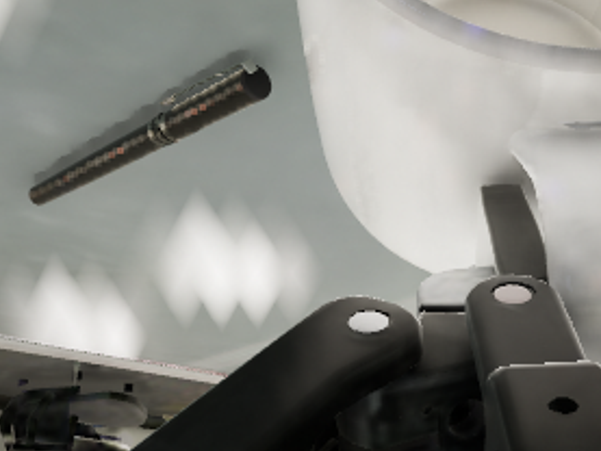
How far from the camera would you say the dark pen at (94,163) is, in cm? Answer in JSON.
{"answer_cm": 35.4}
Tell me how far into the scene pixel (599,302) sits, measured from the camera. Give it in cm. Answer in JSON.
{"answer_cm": 12.9}
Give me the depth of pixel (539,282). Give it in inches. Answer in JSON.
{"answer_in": 5.0}
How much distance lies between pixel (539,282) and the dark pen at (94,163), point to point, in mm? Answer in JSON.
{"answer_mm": 252}
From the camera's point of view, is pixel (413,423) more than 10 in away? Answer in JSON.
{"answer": false}
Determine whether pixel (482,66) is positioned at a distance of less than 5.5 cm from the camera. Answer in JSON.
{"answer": false}
